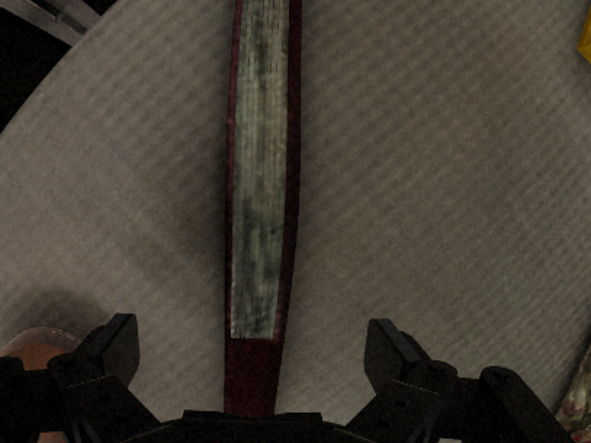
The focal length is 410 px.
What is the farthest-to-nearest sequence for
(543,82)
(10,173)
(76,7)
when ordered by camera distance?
(76,7) → (543,82) → (10,173)

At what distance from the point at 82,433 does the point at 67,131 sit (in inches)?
6.60

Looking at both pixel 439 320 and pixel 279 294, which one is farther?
pixel 439 320

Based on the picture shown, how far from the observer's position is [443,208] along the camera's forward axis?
217 mm

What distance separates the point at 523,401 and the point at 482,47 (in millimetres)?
194

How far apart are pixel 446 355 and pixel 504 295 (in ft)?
0.170

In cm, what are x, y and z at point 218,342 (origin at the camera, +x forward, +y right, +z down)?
(21.5, -4.2, 6.6)

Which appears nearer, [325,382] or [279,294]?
[279,294]

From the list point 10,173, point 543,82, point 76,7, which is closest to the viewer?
point 10,173

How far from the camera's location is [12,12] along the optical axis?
333 mm

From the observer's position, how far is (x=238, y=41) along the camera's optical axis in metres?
0.175

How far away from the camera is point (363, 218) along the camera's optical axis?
0.213 metres

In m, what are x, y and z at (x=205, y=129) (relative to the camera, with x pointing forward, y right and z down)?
(0.198, -0.044, -0.046)

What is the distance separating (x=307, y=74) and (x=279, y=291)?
109mm

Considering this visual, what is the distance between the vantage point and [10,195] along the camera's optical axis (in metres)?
0.191

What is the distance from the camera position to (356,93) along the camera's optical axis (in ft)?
0.665

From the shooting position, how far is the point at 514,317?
23.3 centimetres

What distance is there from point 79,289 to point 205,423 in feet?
0.531

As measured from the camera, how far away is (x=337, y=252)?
21.4 centimetres

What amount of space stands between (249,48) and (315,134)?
54 millimetres

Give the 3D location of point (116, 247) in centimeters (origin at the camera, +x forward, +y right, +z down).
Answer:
(20.2, -9.4, 1.3)

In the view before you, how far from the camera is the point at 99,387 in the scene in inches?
2.98

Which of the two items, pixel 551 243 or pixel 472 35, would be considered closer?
pixel 472 35
